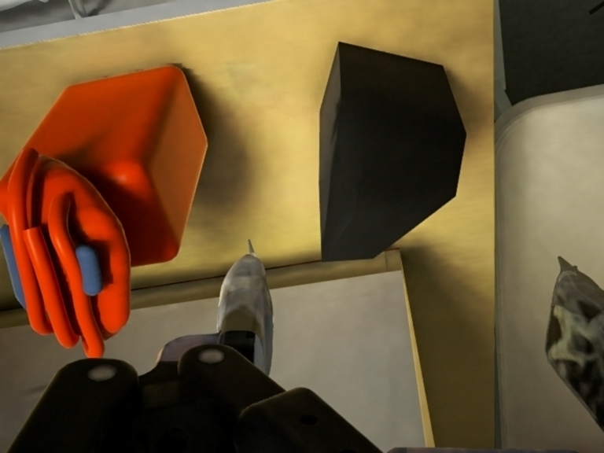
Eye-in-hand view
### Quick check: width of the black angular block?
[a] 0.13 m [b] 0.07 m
b

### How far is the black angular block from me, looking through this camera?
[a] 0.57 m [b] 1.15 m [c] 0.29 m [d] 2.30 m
c

